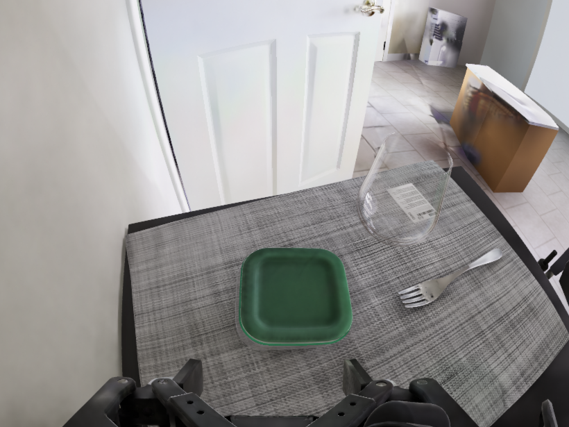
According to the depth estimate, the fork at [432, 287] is 265 mm from the camera.
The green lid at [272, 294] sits 225 mm from the camera.
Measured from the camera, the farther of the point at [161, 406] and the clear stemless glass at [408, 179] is the clear stemless glass at [408, 179].
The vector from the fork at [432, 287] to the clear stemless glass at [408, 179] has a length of 120 mm.
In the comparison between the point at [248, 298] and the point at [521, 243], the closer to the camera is the point at [248, 298].
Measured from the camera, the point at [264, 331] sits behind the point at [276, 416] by 108 mm.
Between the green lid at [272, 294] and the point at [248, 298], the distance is 20 mm.
